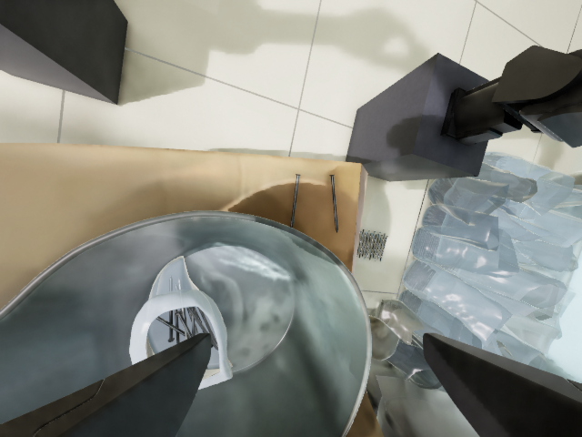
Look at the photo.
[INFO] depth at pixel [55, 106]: 326 millimeters.
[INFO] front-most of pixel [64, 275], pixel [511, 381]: Pixel [511, 381].
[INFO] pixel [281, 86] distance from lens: 410 millimeters.
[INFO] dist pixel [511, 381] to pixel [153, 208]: 252 millimeters.
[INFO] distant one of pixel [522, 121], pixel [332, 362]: Pixel [522, 121].
